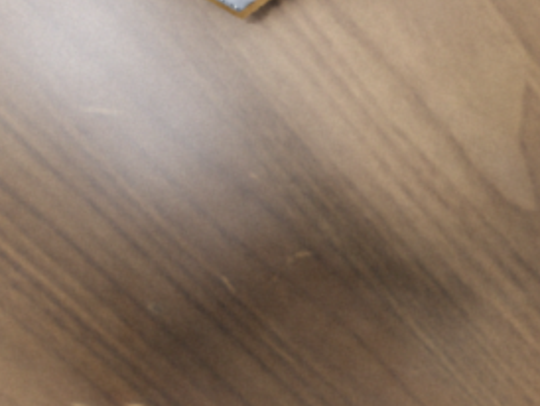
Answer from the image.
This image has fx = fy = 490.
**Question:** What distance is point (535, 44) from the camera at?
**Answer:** The camera is 14.1 cm from point (535, 44).

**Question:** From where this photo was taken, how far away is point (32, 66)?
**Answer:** Roughly 14.6 cm from the viewpoint.

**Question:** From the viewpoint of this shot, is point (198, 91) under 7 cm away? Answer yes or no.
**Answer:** No.

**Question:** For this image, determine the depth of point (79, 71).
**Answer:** The camera is 14.6 cm from point (79, 71).

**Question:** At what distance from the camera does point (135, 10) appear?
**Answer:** 14.2 cm from the camera.

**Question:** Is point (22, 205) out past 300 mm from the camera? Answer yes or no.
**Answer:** No.

